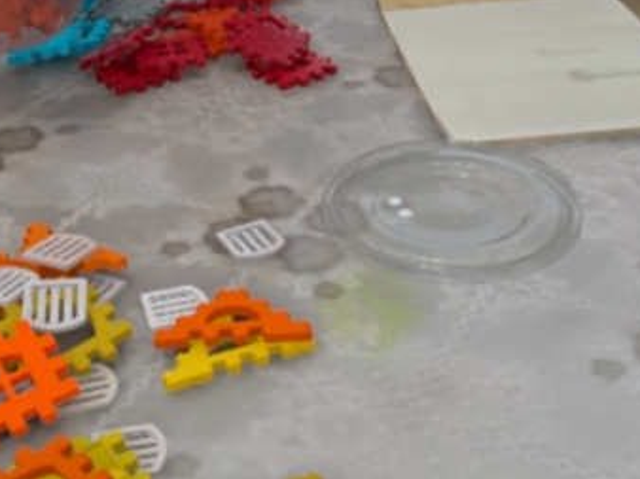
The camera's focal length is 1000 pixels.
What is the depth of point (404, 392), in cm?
44.9
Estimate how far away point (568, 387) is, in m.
0.448
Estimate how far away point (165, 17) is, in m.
0.794
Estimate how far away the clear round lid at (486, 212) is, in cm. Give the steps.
Real size ≈ 14.2 cm
Opposite edges: (320, 212), (582, 212)
Size in the image = 582 - 320 = 262 px
Distance = focal length * real size / size in the image = 1000 * 14.2 / 262 = 54.2 cm
